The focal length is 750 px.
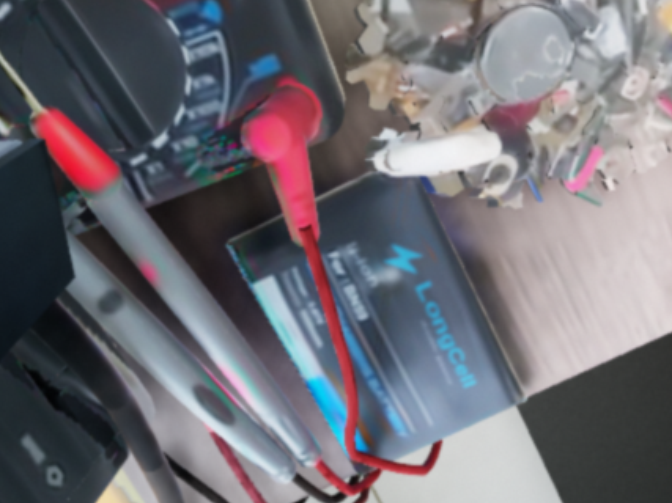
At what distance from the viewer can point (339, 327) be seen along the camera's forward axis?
194 mm

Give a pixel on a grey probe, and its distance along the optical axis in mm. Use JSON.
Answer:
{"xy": [255, 387], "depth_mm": 224}

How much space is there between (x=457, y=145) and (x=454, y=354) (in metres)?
0.07

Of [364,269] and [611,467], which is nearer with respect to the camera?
[364,269]

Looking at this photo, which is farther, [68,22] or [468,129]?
[468,129]

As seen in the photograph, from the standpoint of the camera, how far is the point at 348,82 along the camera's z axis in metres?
0.22

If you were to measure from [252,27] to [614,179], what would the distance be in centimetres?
11.7

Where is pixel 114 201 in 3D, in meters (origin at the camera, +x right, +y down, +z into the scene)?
(-0.053, -0.012, 0.185)

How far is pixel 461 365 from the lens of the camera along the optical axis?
238 mm

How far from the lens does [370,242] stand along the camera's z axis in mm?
226

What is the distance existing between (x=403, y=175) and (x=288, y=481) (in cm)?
10.8

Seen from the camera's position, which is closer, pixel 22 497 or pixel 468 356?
pixel 22 497

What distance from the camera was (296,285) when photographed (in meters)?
0.23

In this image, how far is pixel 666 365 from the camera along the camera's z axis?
78.5 cm

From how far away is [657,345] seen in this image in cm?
77.8

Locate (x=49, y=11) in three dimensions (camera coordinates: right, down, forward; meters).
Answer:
(-0.064, -0.054, 0.173)

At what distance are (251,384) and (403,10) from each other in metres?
0.12

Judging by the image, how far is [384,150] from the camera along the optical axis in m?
0.22
